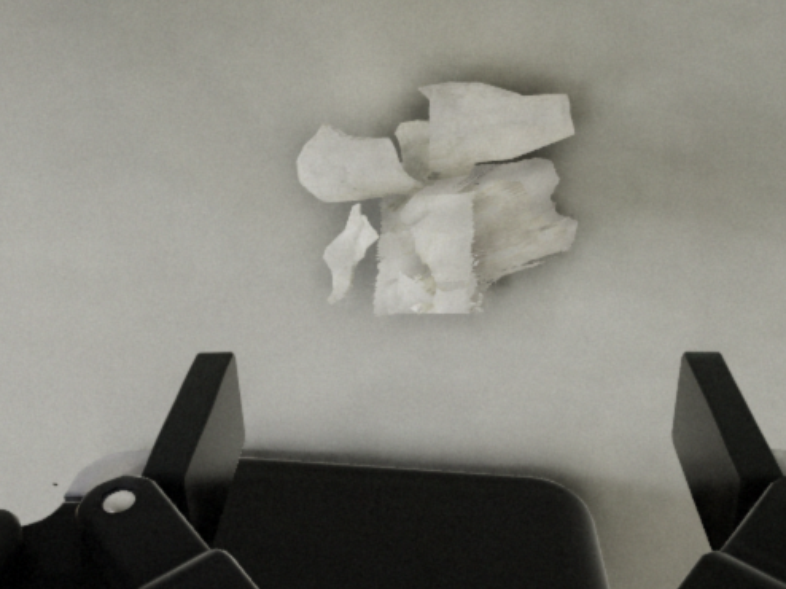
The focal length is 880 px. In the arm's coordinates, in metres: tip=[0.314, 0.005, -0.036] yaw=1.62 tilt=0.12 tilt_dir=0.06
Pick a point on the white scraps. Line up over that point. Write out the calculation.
White scraps: at (454, 249)
Going straight down, the gripper lands at: (455, 250)
Offset right in the image ≈ -0.001 m
Offset up in the image ≈ 0.000 m
Image right, in the arm's axes = (cos(yaw), sin(yaw)) = (cos(1.62), sin(1.62)) = (-0.049, 0.999)
Image up, in the arm's axes = (-sin(yaw), cos(yaw)) = (-0.999, -0.049)
Move = offset right × image right + offset up × image up = -0.001 × (-0.049, 0.999) + 0.000 × (-0.999, -0.049) = (0.000, -0.001) m
New position = tip + move = (0.314, 0.005) + (0.000, -0.001) = (0.314, 0.004) m
Distance to move = √(0.000² + (-0.001)²) = 0.001 m
Lined up already (within 0.02 m)? 0.001 < 0.02, so yes
